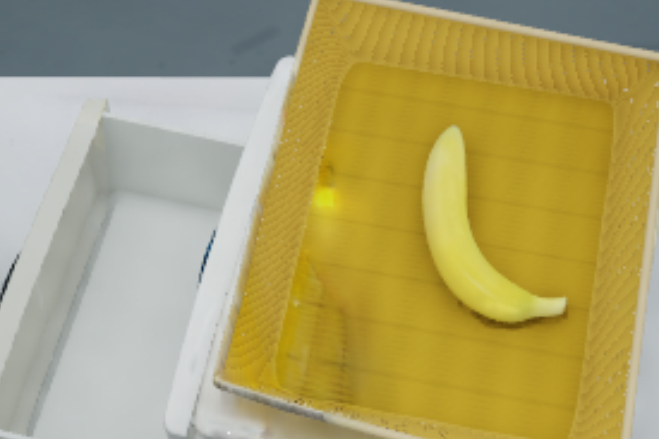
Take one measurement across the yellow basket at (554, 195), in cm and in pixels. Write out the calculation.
Actual size ~ 33.2 cm
Edge pixels: (261, 182), (649, 279)
Size in the image = sqrt((649 - 261)**2 + (279 - 182)**2) = 400 px
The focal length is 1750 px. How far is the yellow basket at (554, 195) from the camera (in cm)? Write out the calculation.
Depth = focal length * actual size / size in the image = 1750 * 33.2 / 400 = 145.3 cm
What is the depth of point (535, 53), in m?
1.571
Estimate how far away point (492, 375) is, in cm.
144.0
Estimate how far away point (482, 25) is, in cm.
156.2
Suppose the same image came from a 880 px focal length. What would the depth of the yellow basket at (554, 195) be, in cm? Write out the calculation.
Depth = focal length * actual size / size in the image = 880 * 33.2 / 400 = 73.0 cm
